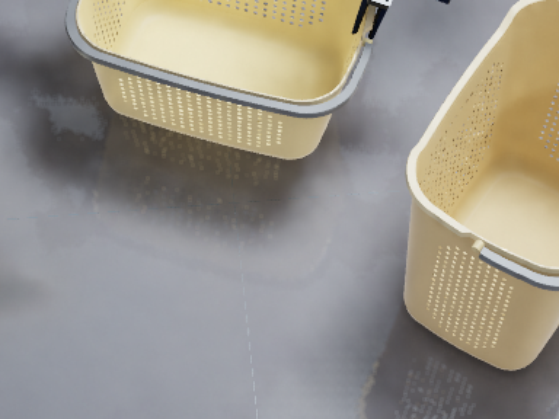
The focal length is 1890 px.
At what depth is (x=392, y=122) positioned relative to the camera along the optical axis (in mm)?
2386

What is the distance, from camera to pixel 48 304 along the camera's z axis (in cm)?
224.6

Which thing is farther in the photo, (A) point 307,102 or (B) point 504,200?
(B) point 504,200

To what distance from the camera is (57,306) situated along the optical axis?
2.245 meters

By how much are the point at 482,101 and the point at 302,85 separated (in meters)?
0.286

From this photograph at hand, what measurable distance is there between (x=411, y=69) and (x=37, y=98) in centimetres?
47.9

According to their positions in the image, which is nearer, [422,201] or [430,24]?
[422,201]

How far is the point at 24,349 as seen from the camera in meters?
2.216

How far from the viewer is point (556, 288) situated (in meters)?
1.923

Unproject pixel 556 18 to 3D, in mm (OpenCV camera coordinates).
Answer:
(310, -214, 2115)

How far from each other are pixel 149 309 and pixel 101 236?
0.375 ft

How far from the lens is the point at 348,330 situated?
7.368ft

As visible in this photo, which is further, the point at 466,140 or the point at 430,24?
the point at 430,24

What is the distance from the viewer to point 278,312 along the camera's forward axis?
2254 mm

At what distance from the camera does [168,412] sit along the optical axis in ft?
7.174

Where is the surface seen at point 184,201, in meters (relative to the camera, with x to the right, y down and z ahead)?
(-0.117, -0.010, 2.320)

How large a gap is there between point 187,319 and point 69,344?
0.142 m

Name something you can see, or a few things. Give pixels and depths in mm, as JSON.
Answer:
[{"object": "large cream basket", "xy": [549, 240], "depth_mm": 2312}]
